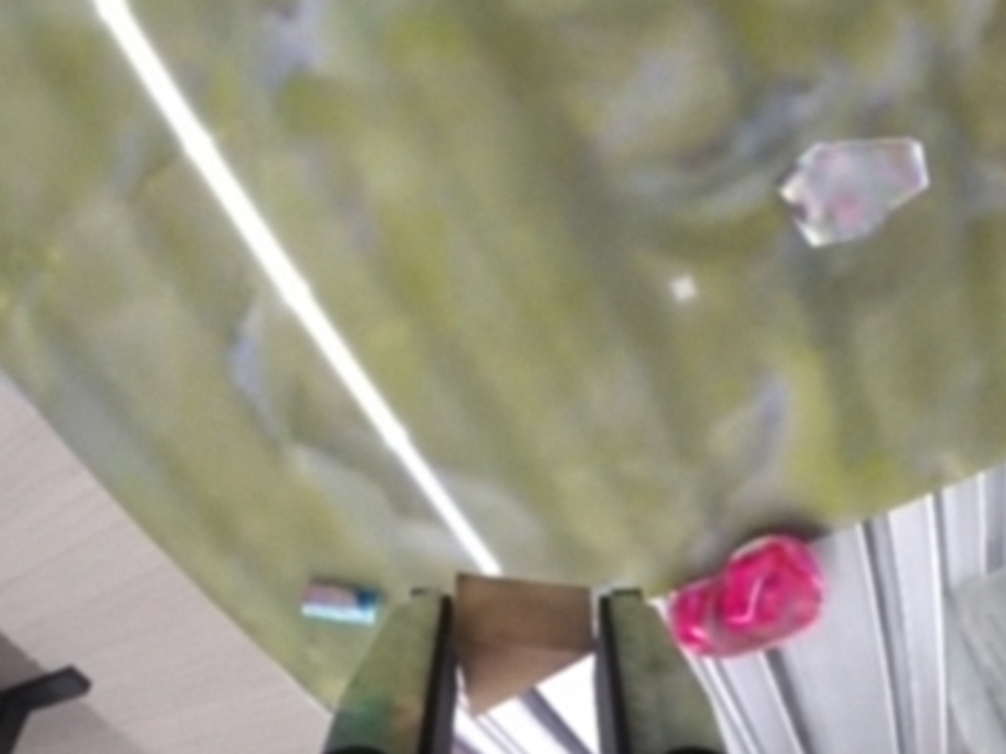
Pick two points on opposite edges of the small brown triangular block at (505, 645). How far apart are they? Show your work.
Real span ≈ 2.1 cm
Opposite edges: (453, 645), (595, 645)
Apparent span = 595 - 453 = 142 px
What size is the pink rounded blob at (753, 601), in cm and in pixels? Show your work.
Real span ≈ 4.3 cm
Opposite edges: (684, 648), (816, 560)
Apparent span = √((816 - 684)² + (648 - 560)²) = 159 px
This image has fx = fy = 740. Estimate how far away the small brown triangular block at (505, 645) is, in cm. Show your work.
Distance from the camera = focal length × real span / apparent span = 740 × 2.1 / 142 = 10.9 cm
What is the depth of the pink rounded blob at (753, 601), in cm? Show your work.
Distance from the camera = focal length × real span / apparent span = 740 × 4.3 / 159 = 20.0 cm
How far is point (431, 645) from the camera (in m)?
0.096
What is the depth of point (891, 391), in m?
0.168
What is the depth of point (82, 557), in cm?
122.0
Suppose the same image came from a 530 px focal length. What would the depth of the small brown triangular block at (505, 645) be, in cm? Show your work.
Distance from the camera = focal length × real span / apparent span = 530 × 2.1 / 142 = 7.8 cm
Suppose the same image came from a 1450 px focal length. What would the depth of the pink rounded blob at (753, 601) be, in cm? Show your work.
Distance from the camera = focal length × real span / apparent span = 1450 × 4.3 / 159 = 39.2 cm
